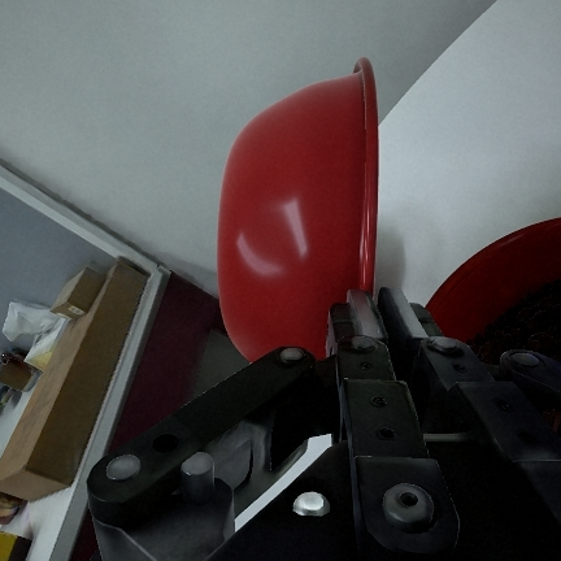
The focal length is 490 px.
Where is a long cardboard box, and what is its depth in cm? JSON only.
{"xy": [95, 335], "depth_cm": 92.1}
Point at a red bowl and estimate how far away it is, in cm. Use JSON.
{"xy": [322, 149], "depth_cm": 17.1}
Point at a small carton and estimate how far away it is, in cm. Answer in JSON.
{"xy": [79, 298], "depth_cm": 99.1}
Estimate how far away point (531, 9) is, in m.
0.510
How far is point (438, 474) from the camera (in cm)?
7.3
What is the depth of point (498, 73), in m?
0.496
